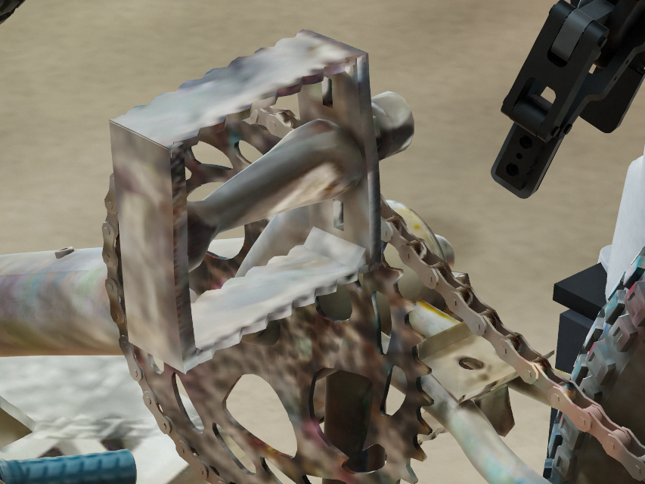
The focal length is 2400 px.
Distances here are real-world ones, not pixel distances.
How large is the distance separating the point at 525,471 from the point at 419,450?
0.051 m

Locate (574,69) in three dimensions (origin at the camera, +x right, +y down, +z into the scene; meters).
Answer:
(0.107, -0.073, 1.017)

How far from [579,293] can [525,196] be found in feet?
1.571

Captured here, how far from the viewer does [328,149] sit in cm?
76.9

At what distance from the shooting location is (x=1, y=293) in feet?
3.700

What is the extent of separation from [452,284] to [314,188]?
0.111 meters

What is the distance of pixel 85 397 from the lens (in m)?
3.064

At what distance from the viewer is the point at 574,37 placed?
1012 millimetres

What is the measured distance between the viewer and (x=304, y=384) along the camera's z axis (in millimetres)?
936

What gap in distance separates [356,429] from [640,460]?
196 mm

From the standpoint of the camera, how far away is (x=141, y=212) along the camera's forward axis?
2.405 feet

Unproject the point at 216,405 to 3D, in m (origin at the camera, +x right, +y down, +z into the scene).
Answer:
(-0.043, 0.067, 0.984)

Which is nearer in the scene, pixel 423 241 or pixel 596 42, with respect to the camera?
pixel 423 241

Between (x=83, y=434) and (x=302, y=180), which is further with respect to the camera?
(x=83, y=434)

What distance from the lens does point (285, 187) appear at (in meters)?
0.760

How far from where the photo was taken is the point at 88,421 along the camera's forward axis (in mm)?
3010

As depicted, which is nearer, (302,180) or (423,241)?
(302,180)

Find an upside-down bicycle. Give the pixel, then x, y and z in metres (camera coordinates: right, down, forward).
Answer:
[327,290], at (0.002, 0.016, 0.779)
